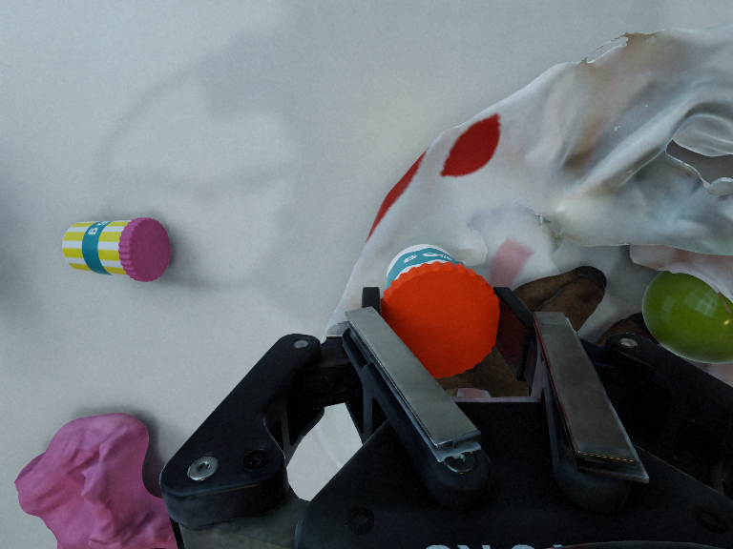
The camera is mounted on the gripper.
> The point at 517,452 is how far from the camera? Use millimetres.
I'd estimate 82 mm.
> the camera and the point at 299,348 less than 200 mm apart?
Yes
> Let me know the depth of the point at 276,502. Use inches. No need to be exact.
Roughly 3 in.
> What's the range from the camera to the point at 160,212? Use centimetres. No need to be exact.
27 cm from the camera.
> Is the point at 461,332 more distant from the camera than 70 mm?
Yes
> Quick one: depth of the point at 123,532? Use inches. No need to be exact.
About 12 in from the camera.
